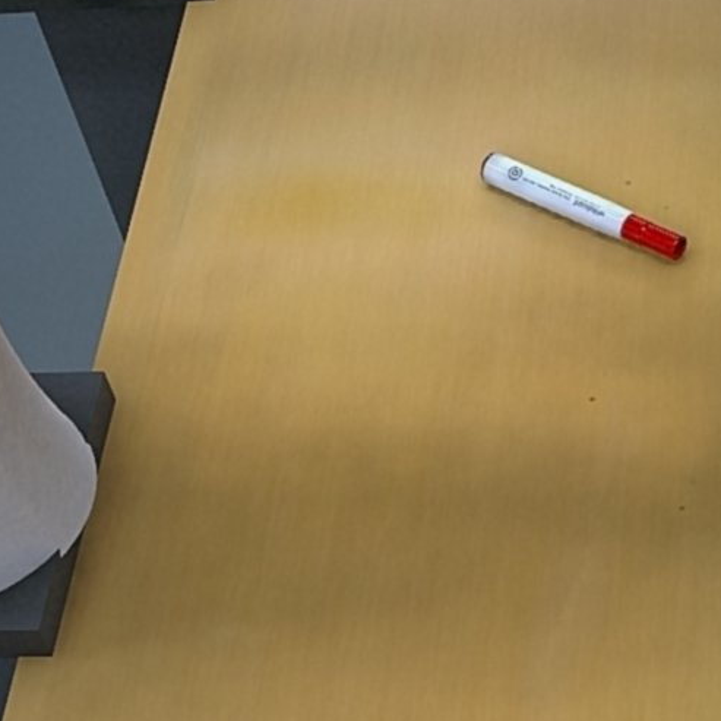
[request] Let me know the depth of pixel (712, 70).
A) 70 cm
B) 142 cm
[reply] B
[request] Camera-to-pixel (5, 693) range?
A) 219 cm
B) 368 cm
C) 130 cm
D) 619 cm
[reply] C
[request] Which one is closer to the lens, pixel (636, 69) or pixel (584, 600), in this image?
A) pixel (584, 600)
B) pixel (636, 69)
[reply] A
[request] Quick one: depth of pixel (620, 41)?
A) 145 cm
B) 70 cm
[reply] A
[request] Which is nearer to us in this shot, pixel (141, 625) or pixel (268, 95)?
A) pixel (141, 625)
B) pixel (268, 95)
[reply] A
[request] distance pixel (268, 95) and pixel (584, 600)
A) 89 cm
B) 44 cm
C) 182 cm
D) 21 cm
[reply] B
